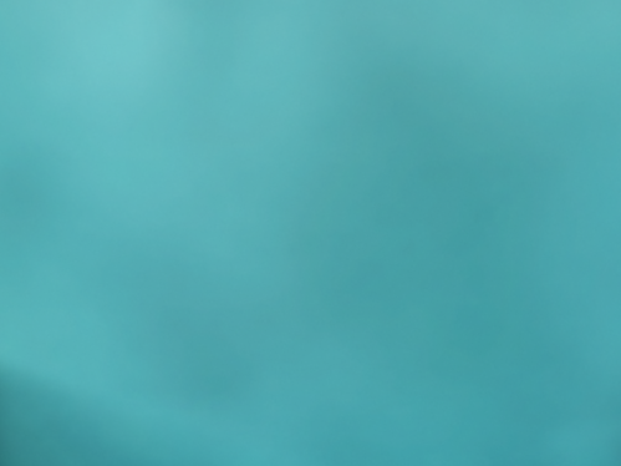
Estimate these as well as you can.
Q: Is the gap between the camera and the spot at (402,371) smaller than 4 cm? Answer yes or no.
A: no
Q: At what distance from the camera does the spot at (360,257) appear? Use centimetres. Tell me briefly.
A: I'd estimate 6.9 cm.
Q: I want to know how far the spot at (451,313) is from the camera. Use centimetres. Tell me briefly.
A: About 7.2 cm.
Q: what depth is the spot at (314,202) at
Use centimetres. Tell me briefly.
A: Roughly 6.7 cm.
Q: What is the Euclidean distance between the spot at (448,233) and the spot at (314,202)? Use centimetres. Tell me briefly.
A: About 0.9 cm apart.
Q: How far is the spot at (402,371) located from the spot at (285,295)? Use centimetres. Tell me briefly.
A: Around 1.1 cm, point to point.
